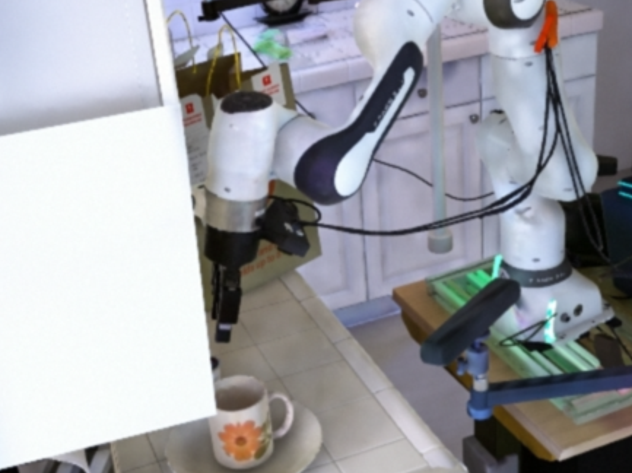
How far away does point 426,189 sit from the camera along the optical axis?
3320 millimetres

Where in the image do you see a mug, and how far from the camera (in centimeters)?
[234, 397], 139.3 centimeters

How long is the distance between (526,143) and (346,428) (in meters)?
0.552

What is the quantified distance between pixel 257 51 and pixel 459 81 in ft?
2.124

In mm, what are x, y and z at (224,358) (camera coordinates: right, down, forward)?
(-149, 197, 1621)

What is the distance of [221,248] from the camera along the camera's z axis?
137.3 cm

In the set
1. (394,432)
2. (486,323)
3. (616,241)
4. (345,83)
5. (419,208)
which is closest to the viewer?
(486,323)

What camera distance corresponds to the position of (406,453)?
4.500 feet

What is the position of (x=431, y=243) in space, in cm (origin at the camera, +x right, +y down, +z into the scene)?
(25.2, 1.4, 220.8)

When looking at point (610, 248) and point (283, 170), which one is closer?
point (283, 170)

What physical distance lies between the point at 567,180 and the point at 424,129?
5.387ft

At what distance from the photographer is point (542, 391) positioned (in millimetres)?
1223

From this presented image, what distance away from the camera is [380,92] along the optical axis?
52.93 inches

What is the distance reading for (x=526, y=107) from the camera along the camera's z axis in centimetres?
161.4

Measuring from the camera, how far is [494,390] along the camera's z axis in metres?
1.219

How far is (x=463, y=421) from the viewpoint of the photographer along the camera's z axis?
2924 mm

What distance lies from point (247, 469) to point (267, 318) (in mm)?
403

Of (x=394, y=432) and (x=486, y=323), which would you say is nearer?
(x=486, y=323)
